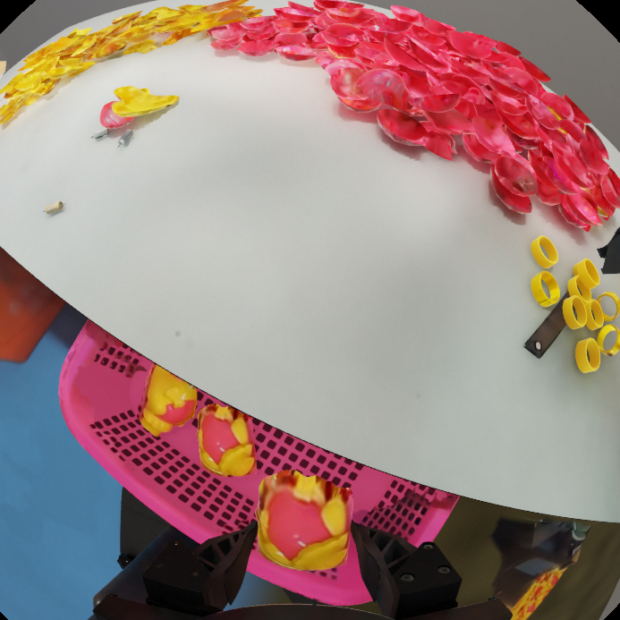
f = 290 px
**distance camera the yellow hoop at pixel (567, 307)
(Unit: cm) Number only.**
16

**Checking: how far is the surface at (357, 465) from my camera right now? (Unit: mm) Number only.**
269

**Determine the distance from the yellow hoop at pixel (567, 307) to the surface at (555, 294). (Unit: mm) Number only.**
15

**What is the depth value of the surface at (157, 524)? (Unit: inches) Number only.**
23

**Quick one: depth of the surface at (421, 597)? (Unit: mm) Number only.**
60

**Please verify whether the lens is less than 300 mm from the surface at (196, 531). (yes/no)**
Yes

